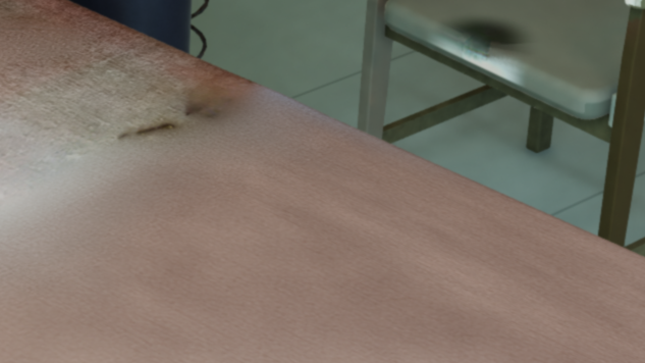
Prompt: Is it the surface at (207, 110) or the surface at (494, 82) that's closer to the camera?
Response: The surface at (207, 110)

Prompt: ok so the chair at (539, 44) and the surface at (77, 301), which one is further away from the camera in this shot
Response: The chair at (539, 44)

Prompt: Find the depth of the surface at (636, 268). Measure in meters. No need to be exact.
Response: 2.8 m

Prompt: Estimate the distance that separates the surface at (124, 102) and the chair at (539, 44). Measure in meters. No need to be exact.
Response: 1.3 m

Prompt: How far is the surface at (124, 102) from me, looking through this camera? Measure in meters. No need to be exact.
Response: 3.0 m

Prompt: How far back from the lens is the surface at (574, 249)? Measure in meters. No need to be exact.
Response: 2.8 m

Prompt: Straight-line distance, the surface at (494, 82) to the surface at (207, 110)? Measure in meters. No need to be exact.
Response: 1.3 m

